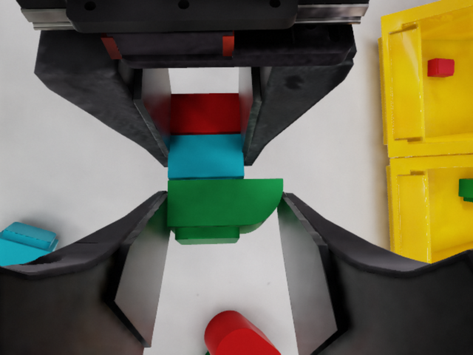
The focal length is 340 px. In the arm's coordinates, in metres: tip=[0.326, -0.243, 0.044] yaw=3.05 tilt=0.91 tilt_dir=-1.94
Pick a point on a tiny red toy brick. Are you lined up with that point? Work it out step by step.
Tiny red toy brick: at (440, 69)
Going straight down, the gripper lands at: (221, 187)
Gap right in the picture ≈ 0.257 m
Gap up in the picture ≈ 0.096 m
Picture right, in the arm's axes = (cos(yaw), sin(yaw)) = (cos(3.05), sin(3.05)) = (-0.996, 0.091)
Picture up, in the arm's axes = (-sin(yaw), cos(yaw)) = (-0.091, -0.996)
Move = gap right · picture right + gap up · picture up = 0.257 · (-0.996, 0.091) + 0.096 · (-0.091, -0.996) = (-0.265, -0.072) m
New position = tip + move = (0.326, -0.243) + (-0.265, -0.072) = (0.061, -0.315) m
Distance to move = √((-0.265)² + (-0.072)²) = 0.275 m
Lined up (within 0.02 m)? 0.275 ≥ 0.02, so no
